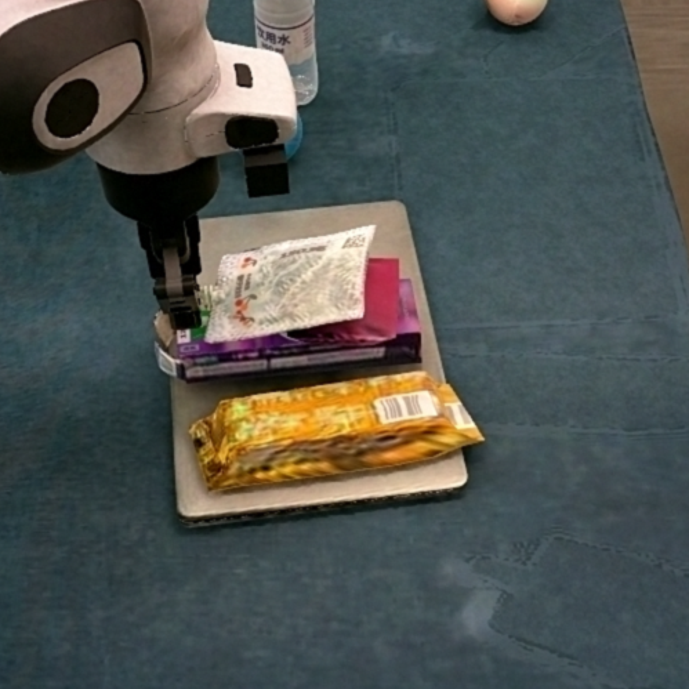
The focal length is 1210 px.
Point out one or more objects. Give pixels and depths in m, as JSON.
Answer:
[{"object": "golden yellow snack package", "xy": [334, 416], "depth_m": 0.866}, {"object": "white spouted pouch", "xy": [322, 271], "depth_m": 0.858}]

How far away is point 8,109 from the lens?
576mm

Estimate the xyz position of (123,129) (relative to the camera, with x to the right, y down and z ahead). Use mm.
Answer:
(-124, -121, 683)

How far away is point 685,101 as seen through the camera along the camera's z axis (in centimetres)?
231.7

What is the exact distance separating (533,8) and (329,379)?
0.495 meters

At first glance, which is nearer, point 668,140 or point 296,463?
point 296,463

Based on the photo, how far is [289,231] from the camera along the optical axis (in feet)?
3.415

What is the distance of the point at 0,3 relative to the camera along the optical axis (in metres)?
0.572

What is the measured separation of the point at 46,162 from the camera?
0.610 metres

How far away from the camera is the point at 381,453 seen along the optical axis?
867mm

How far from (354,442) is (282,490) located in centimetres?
6.6

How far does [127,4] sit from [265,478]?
376 mm

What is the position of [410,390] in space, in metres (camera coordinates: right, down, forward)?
(0.048, 0.033, 0.882)

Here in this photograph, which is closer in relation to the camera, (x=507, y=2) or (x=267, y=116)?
(x=267, y=116)

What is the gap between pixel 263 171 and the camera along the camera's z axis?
71.9cm

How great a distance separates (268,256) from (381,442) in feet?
0.519

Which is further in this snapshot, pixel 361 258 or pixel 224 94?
pixel 361 258

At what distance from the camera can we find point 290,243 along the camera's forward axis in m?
0.890
